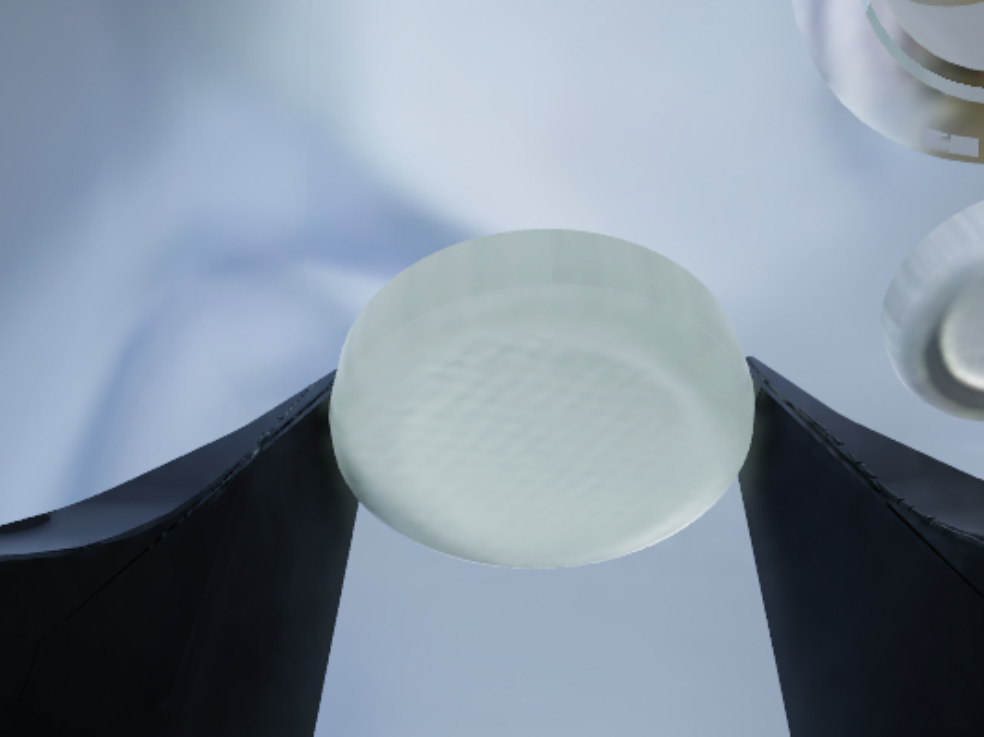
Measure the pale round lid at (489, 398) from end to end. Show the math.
Actual size ~ 6.0 cm
Opposite edges: (330, 398), (755, 398)
Size in the image = 755 - 330 = 425 px
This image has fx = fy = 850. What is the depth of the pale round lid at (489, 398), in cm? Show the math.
Distance = focal length * actual size / size in the image = 850 * 6.0 / 425 = 12.0 cm
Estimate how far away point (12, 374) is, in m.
0.150
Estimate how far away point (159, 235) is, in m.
0.189
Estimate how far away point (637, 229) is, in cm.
20.8
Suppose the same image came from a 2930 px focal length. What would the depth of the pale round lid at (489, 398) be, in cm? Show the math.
Distance = focal length * actual size / size in the image = 2930 * 6.0 / 425 = 41.4 cm
